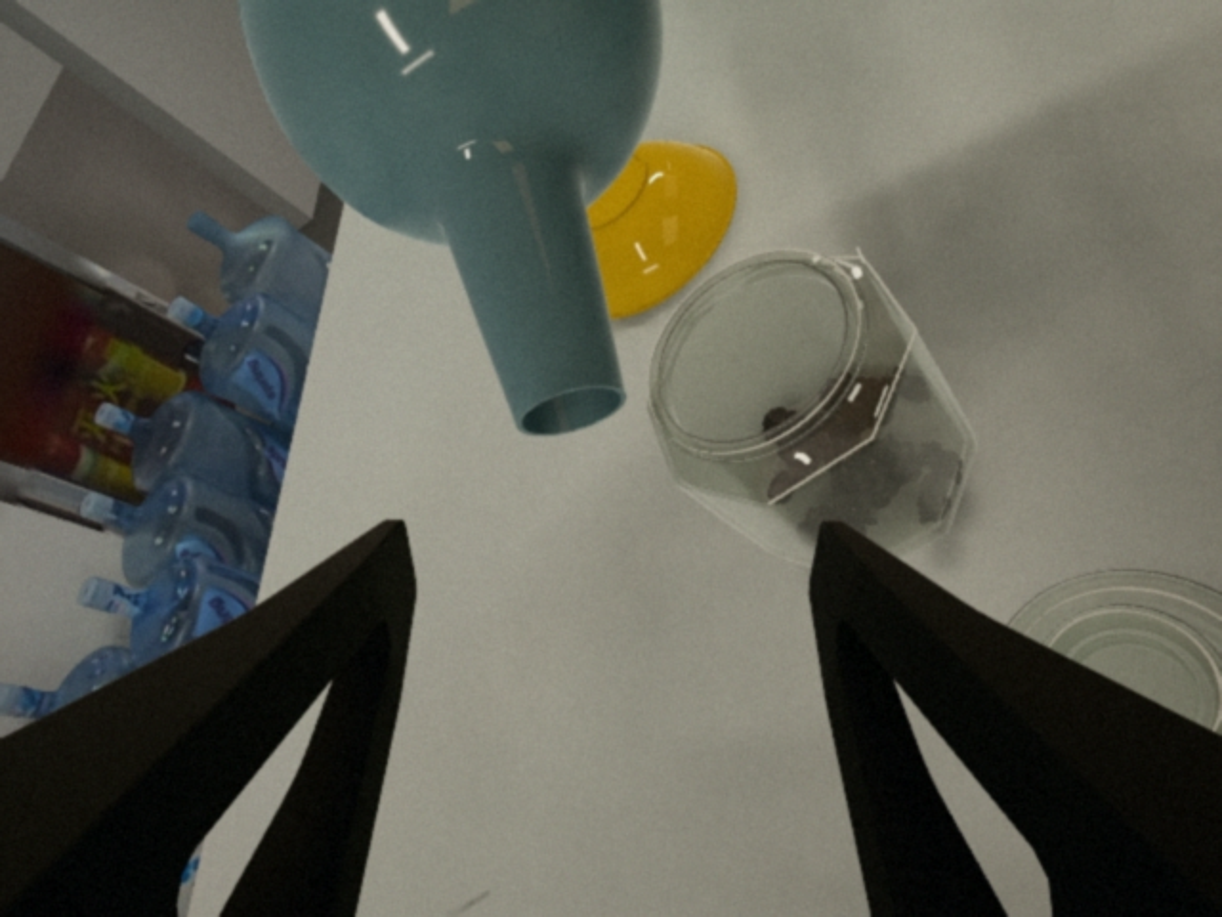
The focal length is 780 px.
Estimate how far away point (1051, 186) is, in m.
0.404
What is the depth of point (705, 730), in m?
0.392
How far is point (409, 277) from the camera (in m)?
0.768
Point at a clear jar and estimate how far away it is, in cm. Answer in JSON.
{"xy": [820, 318], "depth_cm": 37.8}
